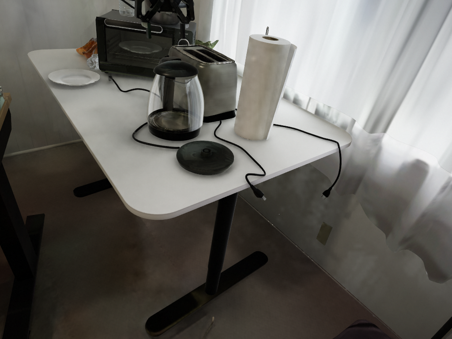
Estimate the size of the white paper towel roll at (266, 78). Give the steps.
Actual size: about 28.9 cm
Endpoints: (255, 140), (274, 36)
Apparent size = sqrt((274 - 255)^2 + (140 - 36)^2) = 106 px
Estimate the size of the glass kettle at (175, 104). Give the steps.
Actual size: about 21.5 cm
Endpoints: (172, 140), (180, 59)
Apparent size = sqrt((180 - 172)^2 + (140 - 59)^2) = 81 px
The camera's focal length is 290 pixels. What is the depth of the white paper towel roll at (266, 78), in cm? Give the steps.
Distance = focal length * actual size / apparent size = 290 * 28.9 / 106 = 79.1 cm
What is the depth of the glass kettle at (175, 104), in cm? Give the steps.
Distance = focal length * actual size / apparent size = 290 * 21.5 / 81 = 77.0 cm
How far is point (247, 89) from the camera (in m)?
0.80
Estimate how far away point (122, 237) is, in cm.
143.6
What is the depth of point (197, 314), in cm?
117.6
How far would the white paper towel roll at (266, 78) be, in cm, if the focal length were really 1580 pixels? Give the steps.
Distance = focal length * actual size / apparent size = 1580 * 28.9 / 106 = 430.8 cm
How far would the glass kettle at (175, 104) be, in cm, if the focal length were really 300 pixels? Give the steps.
Distance = focal length * actual size / apparent size = 300 * 21.5 / 81 = 79.6 cm
